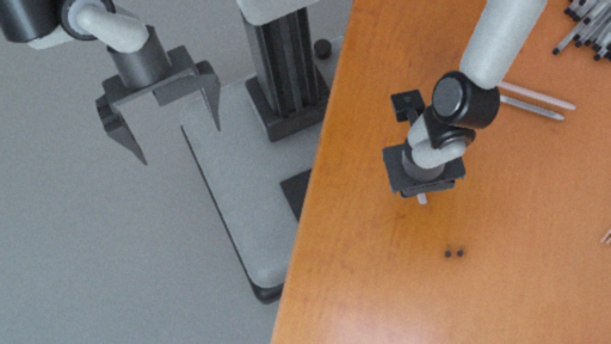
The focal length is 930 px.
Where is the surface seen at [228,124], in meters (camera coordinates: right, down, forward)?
(-0.170, -0.104, 2.047)

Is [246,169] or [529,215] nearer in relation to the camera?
[529,215]

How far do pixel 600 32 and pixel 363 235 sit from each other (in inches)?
19.41

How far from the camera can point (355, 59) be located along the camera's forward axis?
1452mm

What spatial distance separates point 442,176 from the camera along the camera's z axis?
1237 millimetres

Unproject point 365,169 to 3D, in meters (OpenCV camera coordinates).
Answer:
(0.090, -0.004, 1.376)

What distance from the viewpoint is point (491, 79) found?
1.068m

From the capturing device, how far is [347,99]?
1424 mm

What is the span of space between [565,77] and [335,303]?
49.6cm

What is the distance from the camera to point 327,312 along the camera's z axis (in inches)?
50.91

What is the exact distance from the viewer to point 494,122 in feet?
4.561

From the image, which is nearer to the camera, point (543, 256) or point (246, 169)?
point (543, 256)

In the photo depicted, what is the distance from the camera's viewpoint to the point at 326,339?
4.192 feet

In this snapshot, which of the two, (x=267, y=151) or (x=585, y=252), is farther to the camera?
(x=267, y=151)

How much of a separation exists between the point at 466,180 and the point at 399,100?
174mm

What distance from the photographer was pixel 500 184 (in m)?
1.350

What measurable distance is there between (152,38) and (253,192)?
1010 millimetres

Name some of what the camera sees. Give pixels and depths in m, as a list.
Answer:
- grey pen barrel (511, 100): 1.393 m
